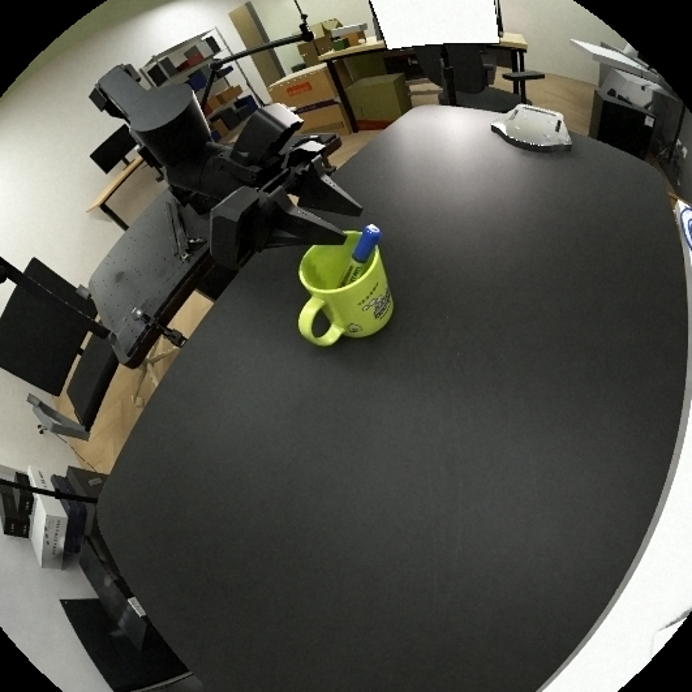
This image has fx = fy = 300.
For the spot at <77, 297> versus the metal plate seen at <532, 132>, closer to the camera is the metal plate seen at <532, 132>.
The estimated depth of the spot at <176, 129> from the camera is 0.161 meters.
As the crow flies, the metal plate seen at <532, 132> to the spot at <63, 546> is 2.118 meters.
The camera is separated from the spot at <538, 516> by 0.209 meters.
From the viewpoint of this photo, the spot at <63, 546> is 0.640 meters away.
The spot at <445, 89> appears at a camera distance of 1.047 meters.
The segment joining the spot at <176, 129> and the spot at <538, 516> has a length of 0.461 meters.
Of the pair the spot at <370, 177> and the spot at <567, 237>, the one farther out is the spot at <370, 177>.
